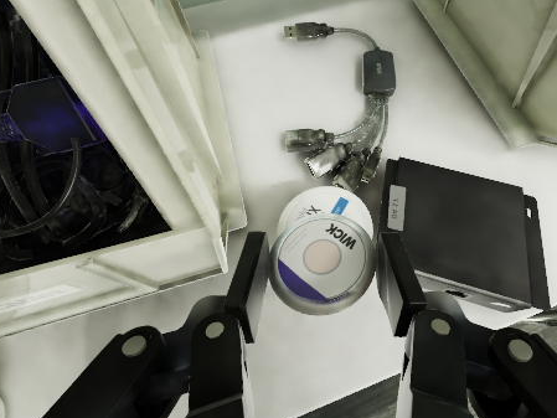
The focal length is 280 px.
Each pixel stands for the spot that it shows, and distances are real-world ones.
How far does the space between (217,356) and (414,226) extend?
0.14 m

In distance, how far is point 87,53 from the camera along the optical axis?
7.8 cm

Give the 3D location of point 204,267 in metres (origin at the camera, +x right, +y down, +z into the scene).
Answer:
(-0.036, 0.031, 0.159)

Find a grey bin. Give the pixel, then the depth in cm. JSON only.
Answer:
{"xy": [171, 98], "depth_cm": 15.9}

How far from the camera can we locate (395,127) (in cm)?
23.1

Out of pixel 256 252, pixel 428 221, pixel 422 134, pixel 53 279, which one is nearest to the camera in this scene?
pixel 256 252

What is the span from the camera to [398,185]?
17.7 cm

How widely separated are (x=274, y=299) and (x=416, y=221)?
106 mm

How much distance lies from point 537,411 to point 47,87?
0.21 meters

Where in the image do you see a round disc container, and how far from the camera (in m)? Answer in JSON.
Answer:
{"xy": [321, 271], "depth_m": 0.112}

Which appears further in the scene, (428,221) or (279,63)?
(279,63)

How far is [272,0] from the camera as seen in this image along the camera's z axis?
1.075 ft

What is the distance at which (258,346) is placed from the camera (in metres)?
0.18

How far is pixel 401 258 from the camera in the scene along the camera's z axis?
9.3cm

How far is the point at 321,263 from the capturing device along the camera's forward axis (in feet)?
0.37

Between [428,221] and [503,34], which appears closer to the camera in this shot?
[428,221]

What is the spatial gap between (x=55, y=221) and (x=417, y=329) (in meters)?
0.18

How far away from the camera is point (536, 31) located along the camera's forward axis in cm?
17.6

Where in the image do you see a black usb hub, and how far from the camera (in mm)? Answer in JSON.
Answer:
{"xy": [357, 168], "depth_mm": 207}

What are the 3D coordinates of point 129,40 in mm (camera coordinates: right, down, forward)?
(-35, -42, 77)
